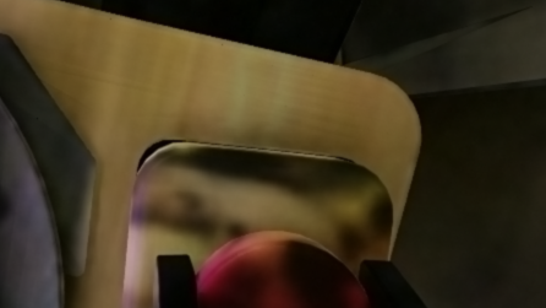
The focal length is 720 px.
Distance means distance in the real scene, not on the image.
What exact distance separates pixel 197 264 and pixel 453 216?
1.10m

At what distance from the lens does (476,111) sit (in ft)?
4.06

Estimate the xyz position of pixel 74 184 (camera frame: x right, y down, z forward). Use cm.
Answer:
(-6.8, 1.0, 24.0)

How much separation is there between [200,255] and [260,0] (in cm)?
102.2

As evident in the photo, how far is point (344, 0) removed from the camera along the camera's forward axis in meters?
0.71

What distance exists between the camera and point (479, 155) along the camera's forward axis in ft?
4.08

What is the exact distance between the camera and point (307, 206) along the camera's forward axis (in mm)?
188

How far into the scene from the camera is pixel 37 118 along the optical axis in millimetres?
239

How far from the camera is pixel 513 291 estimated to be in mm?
1263

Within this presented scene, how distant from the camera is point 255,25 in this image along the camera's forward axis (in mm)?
1167

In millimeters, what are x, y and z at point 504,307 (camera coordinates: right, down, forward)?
(385, 260, 1262)

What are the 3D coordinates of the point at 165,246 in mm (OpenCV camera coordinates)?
(-27, 24, 182)

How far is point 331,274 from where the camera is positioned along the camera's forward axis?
0.15 m

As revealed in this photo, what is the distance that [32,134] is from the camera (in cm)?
23.7
